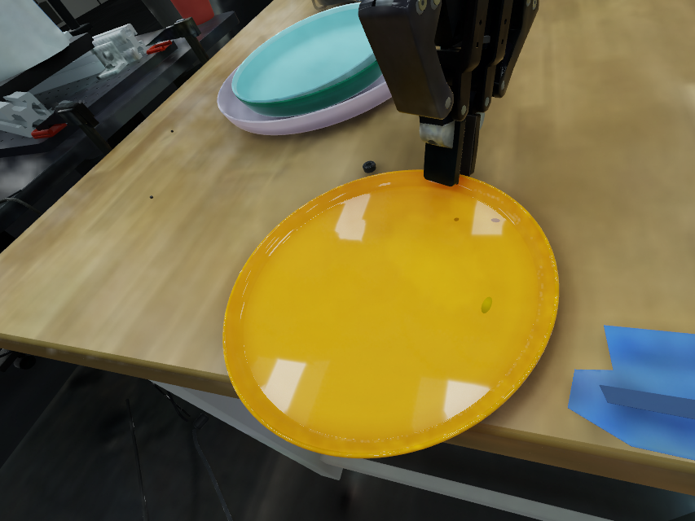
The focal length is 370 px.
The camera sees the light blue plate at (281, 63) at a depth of 45.5 centimeters.
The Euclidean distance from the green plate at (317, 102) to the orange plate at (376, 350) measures 26.0 centimeters.
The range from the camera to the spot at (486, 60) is 19.4 centimeters.
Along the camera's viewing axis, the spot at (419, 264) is 20.4 centimeters out.
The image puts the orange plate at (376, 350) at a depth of 17.9 centimeters.
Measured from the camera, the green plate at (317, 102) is 35.2 centimeters away.
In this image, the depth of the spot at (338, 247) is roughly 23.3 centimeters.
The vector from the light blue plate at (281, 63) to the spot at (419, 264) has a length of 36.7 centimeters.
